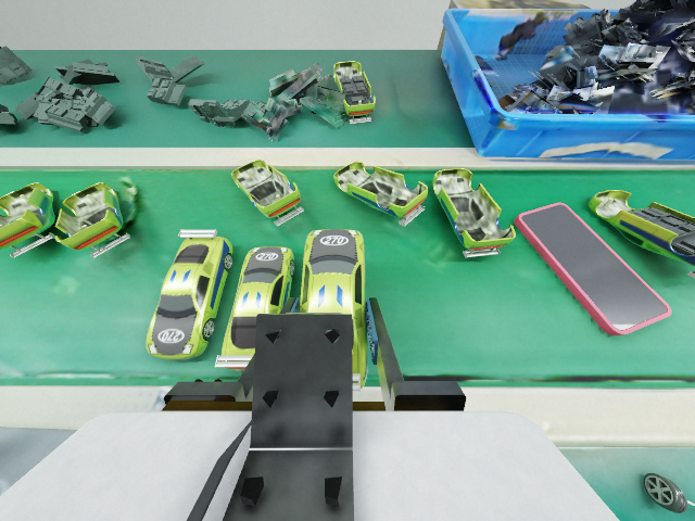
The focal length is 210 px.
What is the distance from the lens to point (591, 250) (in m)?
0.27

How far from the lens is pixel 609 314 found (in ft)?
0.76

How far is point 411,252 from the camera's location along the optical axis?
0.28 metres

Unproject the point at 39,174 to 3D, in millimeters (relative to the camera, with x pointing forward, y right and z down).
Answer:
(343, -497, -139)

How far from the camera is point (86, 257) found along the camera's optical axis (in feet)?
0.90

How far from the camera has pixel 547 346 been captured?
0.744 ft

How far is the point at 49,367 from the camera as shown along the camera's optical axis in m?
0.22

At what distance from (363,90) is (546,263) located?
1.305 ft

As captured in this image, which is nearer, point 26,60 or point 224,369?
point 224,369

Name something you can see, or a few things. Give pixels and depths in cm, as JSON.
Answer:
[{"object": "phone", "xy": [568, 253], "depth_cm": 26.6}, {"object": "green car shell", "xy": [279, 199], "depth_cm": 25.9}]

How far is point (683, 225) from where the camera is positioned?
0.844ft

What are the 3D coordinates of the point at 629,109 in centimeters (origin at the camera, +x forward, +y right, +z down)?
(32.4, 43.0, -23.1)

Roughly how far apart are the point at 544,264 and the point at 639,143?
0.861 ft

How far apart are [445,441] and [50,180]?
59.7 centimetres

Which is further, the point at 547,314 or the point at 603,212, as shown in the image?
the point at 603,212

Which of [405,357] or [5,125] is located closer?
[405,357]

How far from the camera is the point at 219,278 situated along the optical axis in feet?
0.80

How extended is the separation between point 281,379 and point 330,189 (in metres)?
0.30
